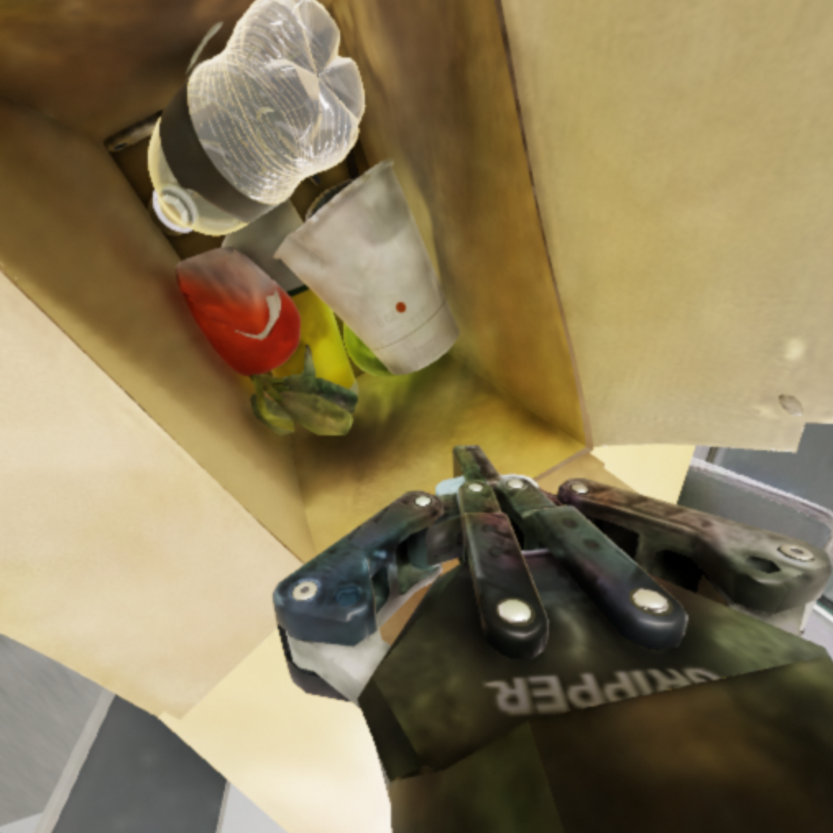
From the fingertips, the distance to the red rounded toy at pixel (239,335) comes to 15 centimetres.
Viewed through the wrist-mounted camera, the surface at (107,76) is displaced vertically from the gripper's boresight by 16 centimetres up.
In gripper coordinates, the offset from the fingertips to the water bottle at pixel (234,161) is 11 centimetres to the left, 13 centimetres up and 8 centimetres forward.
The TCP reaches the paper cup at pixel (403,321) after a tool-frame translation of 2 centimetres to the left, 5 centimetres up and 10 centimetres forward.
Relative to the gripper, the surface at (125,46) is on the left.
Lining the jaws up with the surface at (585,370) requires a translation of 6 centimetres to the right and 4 centimetres up.
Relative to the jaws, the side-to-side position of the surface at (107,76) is 16 centimetres to the left.
